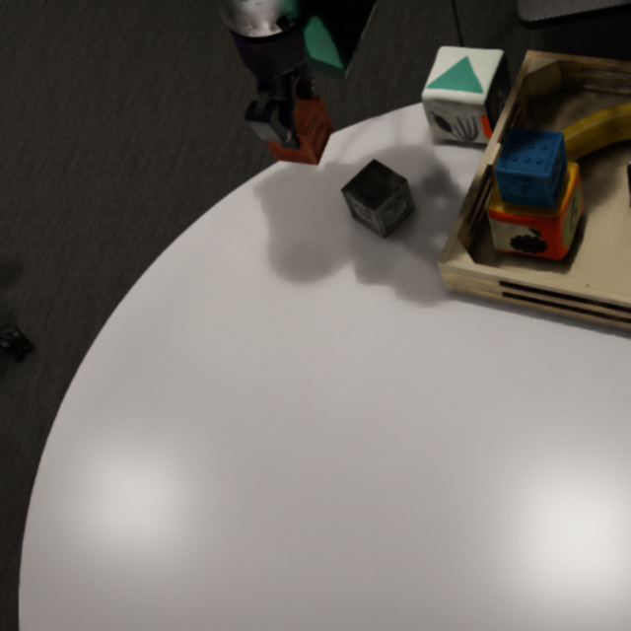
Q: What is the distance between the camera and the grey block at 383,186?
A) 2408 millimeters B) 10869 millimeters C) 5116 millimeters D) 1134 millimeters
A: D
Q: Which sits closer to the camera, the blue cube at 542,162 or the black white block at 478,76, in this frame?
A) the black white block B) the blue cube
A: B
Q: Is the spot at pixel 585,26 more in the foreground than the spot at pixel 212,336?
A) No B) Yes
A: A
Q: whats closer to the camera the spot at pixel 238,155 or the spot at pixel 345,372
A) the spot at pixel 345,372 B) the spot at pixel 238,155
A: A
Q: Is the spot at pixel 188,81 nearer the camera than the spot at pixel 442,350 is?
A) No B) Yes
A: A
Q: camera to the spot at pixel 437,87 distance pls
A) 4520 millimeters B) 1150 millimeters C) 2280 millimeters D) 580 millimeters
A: B
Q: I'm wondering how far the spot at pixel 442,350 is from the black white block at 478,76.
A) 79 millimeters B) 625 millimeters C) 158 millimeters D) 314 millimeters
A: D
